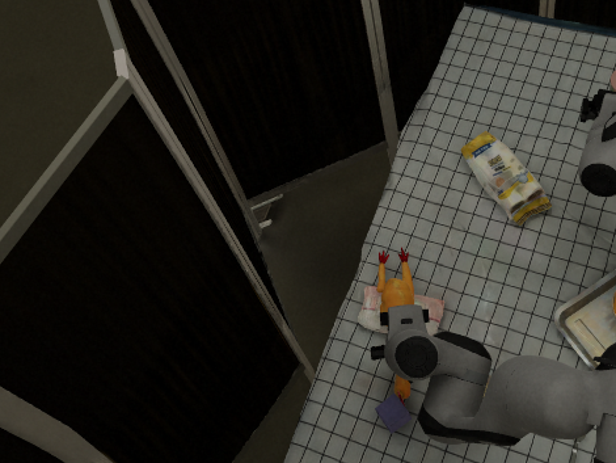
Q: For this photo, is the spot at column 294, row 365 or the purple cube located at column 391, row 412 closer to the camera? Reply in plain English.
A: It looks like the purple cube located at column 391, row 412 is nearer.
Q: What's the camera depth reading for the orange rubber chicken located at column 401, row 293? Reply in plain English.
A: 1.77 m, roughly.
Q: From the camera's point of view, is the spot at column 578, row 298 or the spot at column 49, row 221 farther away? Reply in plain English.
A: The spot at column 578, row 298.
